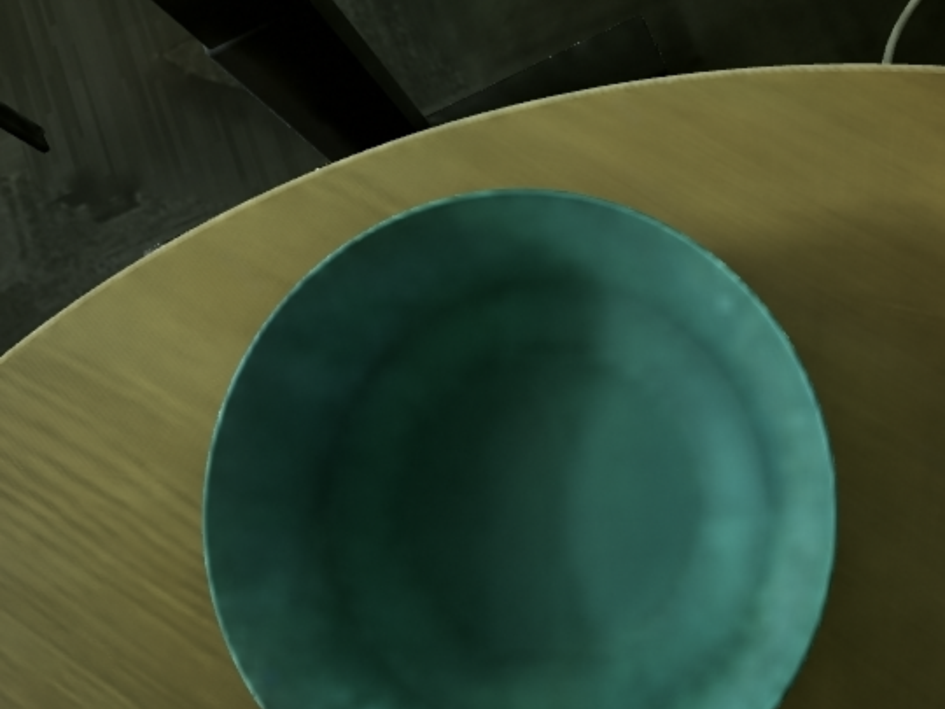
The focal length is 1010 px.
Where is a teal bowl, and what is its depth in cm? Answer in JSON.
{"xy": [440, 503], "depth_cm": 32.8}
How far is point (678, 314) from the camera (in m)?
0.308
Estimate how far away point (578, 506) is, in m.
0.321
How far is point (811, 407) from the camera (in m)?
0.255
